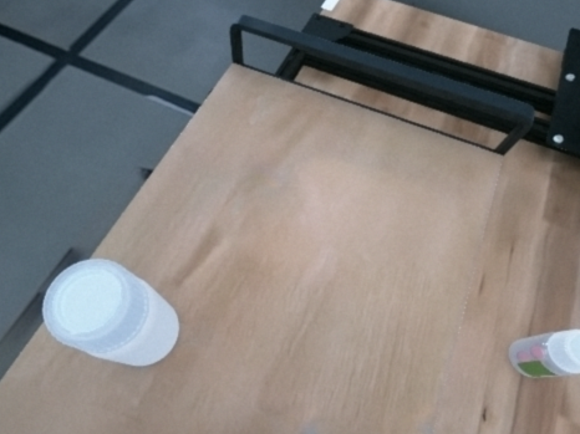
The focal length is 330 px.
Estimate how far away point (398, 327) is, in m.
0.171
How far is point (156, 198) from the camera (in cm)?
19.9
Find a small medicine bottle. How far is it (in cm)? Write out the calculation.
Pixel: (533, 364)
Edges: (535, 335), (544, 376)
Size in the image = √((544 - 535)² + (376 - 335)²) = 42 px
Real size ≈ 3.3 cm
Distance from the camera = focal length × real size / size in the image = 330 × 3.3 / 42 = 25.9 cm
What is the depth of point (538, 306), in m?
0.326
